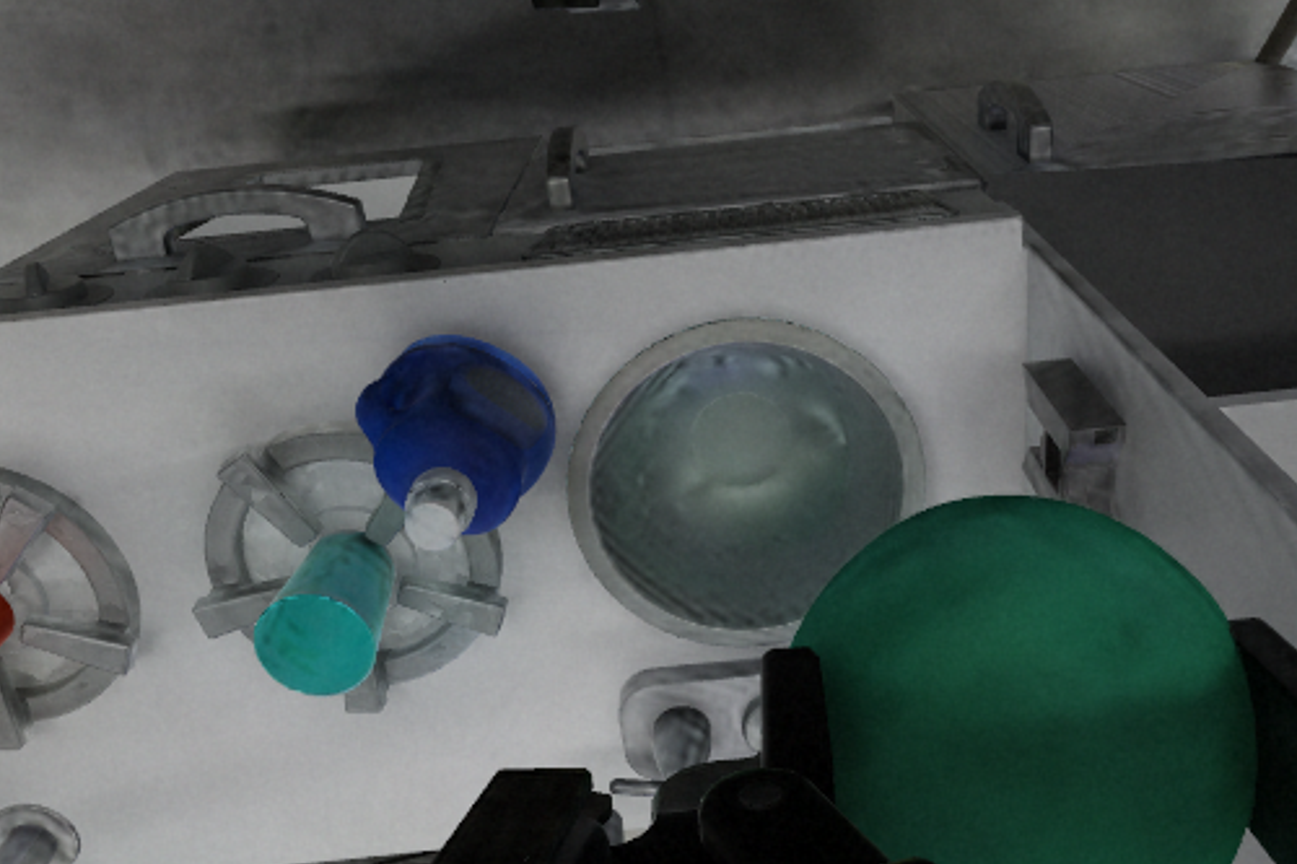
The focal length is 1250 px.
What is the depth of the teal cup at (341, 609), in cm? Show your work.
Actual span ~ 7.7 cm
Opposite edges: (282, 686), (387, 550)
Span in the image = sqrt((387 - 282)**2 + (686 - 550)**2) = 172 px
Distance from the camera = focal length * actual span / span in the image = 1250 * 7.7 / 172 = 56.0 cm
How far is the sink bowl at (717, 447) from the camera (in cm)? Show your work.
Actual span ~ 16.2 cm
Opposite edges: (612, 596), (855, 353)
Span in the image = sqrt((855 - 612)**2 + (596 - 353)**2) = 344 px
Distance from the camera = focal length * actual span / span in the image = 1250 * 16.2 / 344 = 58.9 cm
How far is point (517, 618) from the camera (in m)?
0.601
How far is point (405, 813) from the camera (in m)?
0.649
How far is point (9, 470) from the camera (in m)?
0.551
